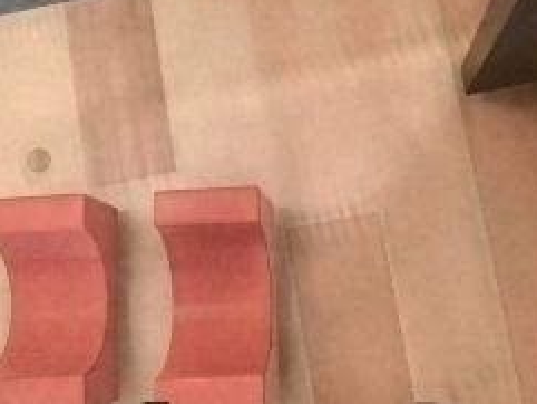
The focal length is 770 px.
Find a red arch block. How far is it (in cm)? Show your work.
Position in the image: (228, 306)
Edges: (174, 300), (276, 300)
Apparent size = 276 − 174 = 102 px
Actual size ≈ 3.0 cm
Depth = focal length × actual size / apparent size = 770 × 3.0 / 102 = 22.6 cm
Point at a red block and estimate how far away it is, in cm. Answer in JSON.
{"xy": [79, 335], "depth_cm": 22.4}
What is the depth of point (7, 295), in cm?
24.1
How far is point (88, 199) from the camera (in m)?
0.215
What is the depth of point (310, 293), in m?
0.233
